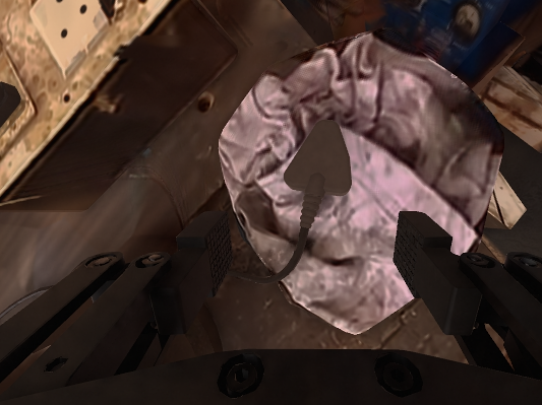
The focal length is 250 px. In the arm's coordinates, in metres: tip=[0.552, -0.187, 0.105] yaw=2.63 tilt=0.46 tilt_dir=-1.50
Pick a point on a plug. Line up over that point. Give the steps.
Plug: at (312, 162)
Where the gripper would land: (343, 229)
Gap right in the image ≈ -0.012 m
Gap up in the image ≈ 0.034 m
Image right, in the arm's axes = (cos(yaw), sin(yaw)) = (cos(2.63), sin(2.63)) = (-0.872, 0.490)
Image up, in the arm's axes = (-sin(yaw), cos(yaw)) = (-0.490, -0.872)
Move = gap right · image right + gap up · image up = -0.012 · (-0.872, 0.490) + 0.034 · (-0.490, -0.872) = (-0.006, -0.036) m
New position = tip + move = (0.552, -0.187) + (-0.006, -0.036) = (0.546, -0.223) m
Length of the move = √((-0.006)² + (-0.036)²) = 0.036 m
Lined up before moving (within 0.02 m)? 0.036 ≥ 0.02, so no
